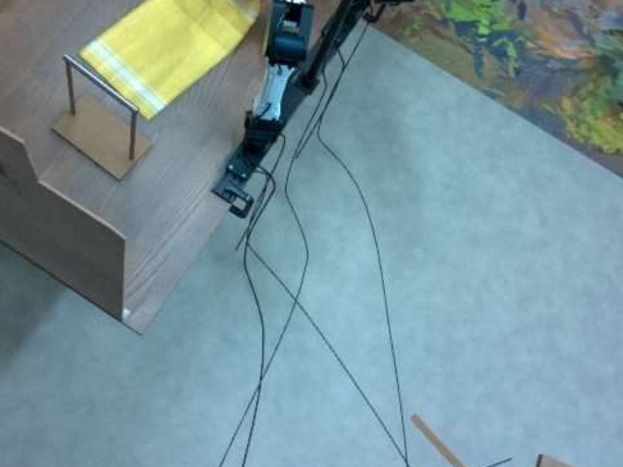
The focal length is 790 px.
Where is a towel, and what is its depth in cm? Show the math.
Location: (206, 26)
Opposite edges: (145, 1), (212, 67)
Span in the image = sqrt((212 - 145)**2 + (67 - 1)**2) = 94 px
True span ~ 26.7 cm
Distance = focal length * true span / span in the image = 790 * 26.7 / 94 = 224.4 cm
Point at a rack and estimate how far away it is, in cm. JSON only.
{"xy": [115, 138], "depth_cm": 199.9}
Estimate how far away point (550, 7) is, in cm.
258.4
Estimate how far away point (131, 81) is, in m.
2.075
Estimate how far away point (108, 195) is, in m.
1.955
